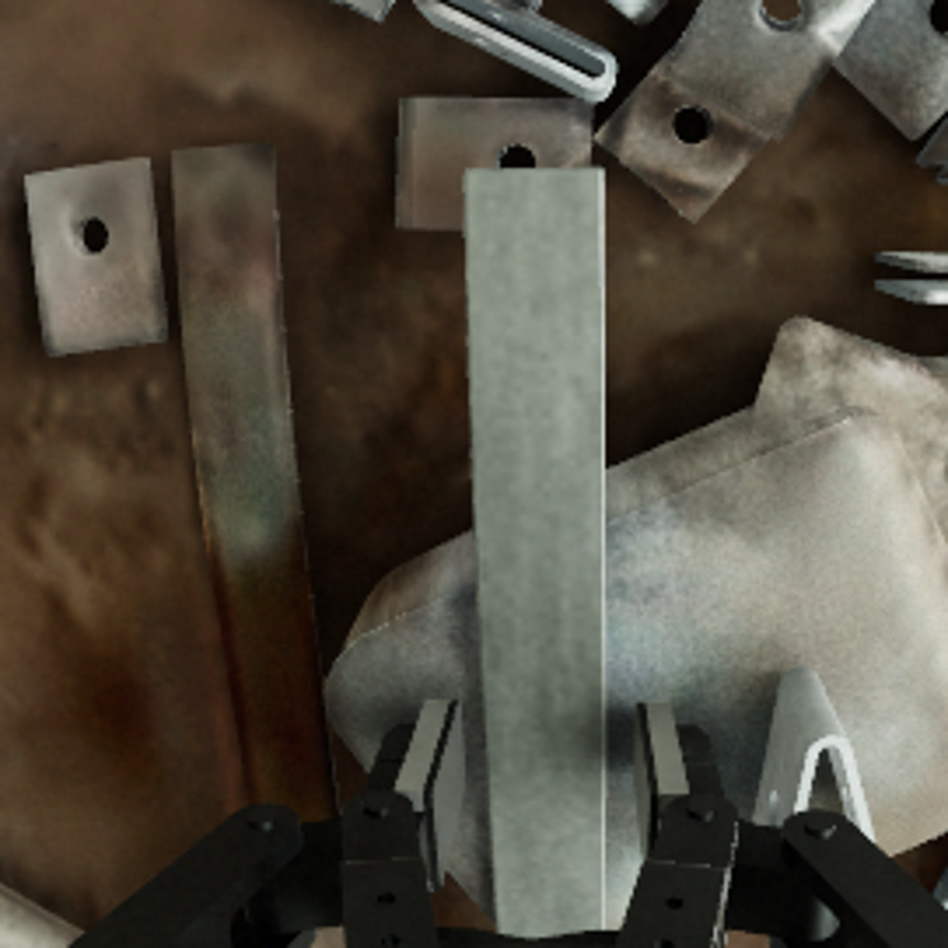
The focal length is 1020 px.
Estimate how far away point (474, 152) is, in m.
0.21
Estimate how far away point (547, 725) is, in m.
0.20
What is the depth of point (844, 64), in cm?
20.8
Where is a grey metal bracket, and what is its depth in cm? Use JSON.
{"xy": [799, 750], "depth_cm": 17.9}
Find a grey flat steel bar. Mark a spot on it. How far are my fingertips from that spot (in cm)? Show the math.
Where the fingertips would meet: at (547, 756), depth ≈ 19.6 cm
Grey flat steel bar: at (536, 320), depth ≈ 18.0 cm
Ahead = object depth − fingertip depth = 18.0 − 19.6 = -1.6 cm
Right of the fingertips ≈ -0.1 cm
Down from the fingertips ≈ -8.4 cm
Total distance = √(ahead² + right² + down²) = √((-1.6)² + (-0.1)² + (-8.4)²) = 8.6 cm
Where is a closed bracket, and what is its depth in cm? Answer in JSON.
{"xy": [725, 40], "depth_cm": 19.3}
